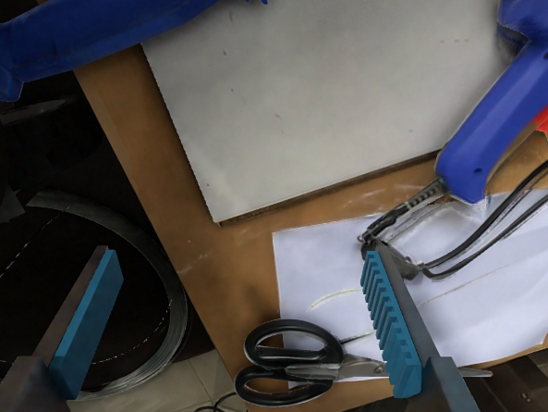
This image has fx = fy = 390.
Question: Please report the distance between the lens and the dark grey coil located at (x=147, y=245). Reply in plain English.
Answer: It's about 487 mm away.

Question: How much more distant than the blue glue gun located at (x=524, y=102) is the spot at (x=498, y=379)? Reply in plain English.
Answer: Estimated 124 mm.

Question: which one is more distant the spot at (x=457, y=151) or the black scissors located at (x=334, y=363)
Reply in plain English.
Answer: The black scissors located at (x=334, y=363) is deeper.

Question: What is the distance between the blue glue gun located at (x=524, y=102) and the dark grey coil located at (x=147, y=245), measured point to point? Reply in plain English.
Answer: About 421 mm.

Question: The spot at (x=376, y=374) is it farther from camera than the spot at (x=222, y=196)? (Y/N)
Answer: Y

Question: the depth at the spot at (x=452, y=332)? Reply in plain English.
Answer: Estimated at 290 mm.

